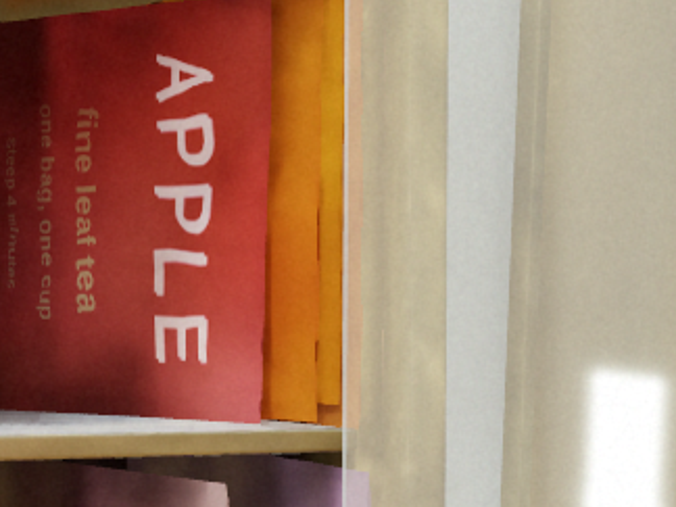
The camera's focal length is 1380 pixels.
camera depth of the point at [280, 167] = 8in
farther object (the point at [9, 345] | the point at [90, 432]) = The point at [9, 345]
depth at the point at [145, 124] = 8in
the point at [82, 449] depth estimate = 7in
